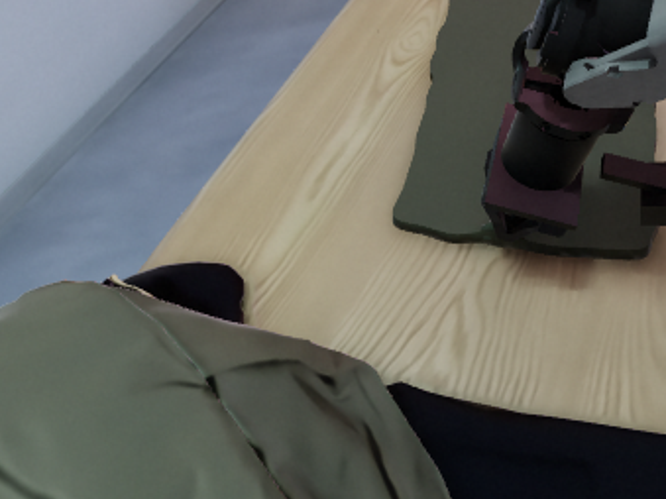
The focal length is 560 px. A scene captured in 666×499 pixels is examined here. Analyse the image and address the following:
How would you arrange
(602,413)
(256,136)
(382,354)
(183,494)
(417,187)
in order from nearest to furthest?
(183,494)
(602,413)
(382,354)
(417,187)
(256,136)

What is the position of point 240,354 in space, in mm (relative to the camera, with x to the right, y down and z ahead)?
(-67, 77, 421)

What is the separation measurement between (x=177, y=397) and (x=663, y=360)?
35.8 cm

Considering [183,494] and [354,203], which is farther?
[354,203]

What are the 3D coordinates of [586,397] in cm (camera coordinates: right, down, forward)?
(19.2, 11.2, 42.0)

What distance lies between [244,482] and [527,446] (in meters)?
0.201

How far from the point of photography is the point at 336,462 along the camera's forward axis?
15.46 inches

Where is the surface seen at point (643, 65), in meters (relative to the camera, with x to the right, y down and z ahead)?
(0.151, -0.089, 0.263)

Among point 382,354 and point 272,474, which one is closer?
point 272,474

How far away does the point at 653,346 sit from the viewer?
427 mm

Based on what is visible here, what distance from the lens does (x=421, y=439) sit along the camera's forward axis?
42.7 centimetres

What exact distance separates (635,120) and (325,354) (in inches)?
14.74

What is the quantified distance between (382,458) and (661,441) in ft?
0.640

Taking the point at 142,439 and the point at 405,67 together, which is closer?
the point at 142,439

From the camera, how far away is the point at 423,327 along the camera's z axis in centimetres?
48.6

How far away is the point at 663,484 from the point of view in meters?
0.371

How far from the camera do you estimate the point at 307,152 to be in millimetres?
638

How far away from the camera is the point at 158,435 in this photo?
37.6 centimetres

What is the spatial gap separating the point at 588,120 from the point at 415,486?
267 mm

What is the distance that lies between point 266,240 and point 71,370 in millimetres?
226

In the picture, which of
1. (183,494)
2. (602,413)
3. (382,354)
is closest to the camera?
(183,494)

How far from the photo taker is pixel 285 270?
1.824 ft

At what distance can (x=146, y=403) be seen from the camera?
389 mm
